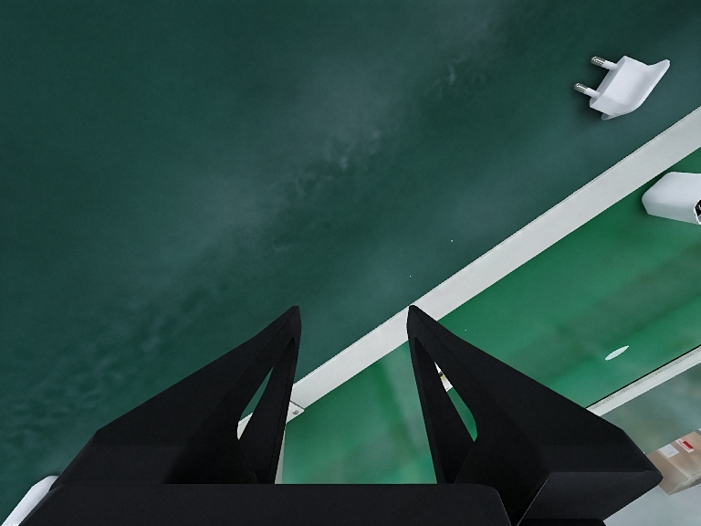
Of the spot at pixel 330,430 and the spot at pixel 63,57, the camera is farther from the spot at pixel 330,430.
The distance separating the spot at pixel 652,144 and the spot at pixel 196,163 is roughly 0.389m.
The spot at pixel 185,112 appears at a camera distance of 0.154m.
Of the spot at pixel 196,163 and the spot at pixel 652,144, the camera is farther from the spot at pixel 652,144.
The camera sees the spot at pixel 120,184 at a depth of 0.165m.
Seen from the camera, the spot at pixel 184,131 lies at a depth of 0.158m.
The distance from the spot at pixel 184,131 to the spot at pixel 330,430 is 0.380m.
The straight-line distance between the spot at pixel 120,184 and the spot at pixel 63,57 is 0.068m.
